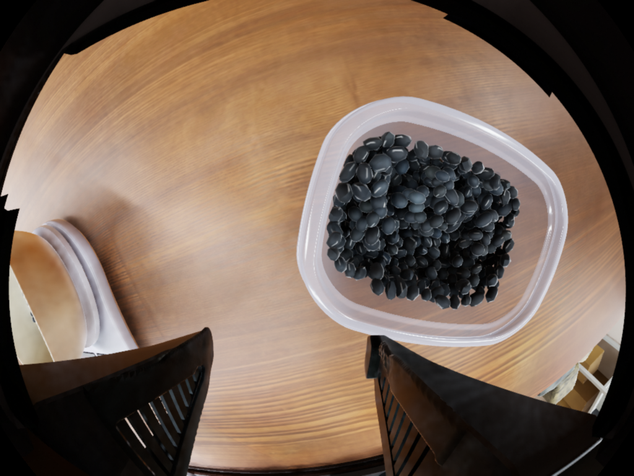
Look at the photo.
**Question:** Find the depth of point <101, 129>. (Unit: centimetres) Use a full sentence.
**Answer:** The distance from the camera to point <101, 129> is 16.2 cm.

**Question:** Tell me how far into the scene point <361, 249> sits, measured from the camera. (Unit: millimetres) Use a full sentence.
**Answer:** Point <361, 249> appears at a camera distance of 158 mm.

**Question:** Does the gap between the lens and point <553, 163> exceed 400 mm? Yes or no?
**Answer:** No.

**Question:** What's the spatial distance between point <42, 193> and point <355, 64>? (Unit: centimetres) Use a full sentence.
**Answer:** From point <42, 193> to point <355, 64> it is 37.2 cm.

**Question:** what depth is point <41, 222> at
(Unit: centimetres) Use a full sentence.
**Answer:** From the viewpoint of this photo, point <41, 222> is 18.3 cm away.

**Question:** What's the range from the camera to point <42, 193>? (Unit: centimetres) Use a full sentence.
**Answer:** Seen from the camera, point <42, 193> lies at a depth of 17.4 cm.

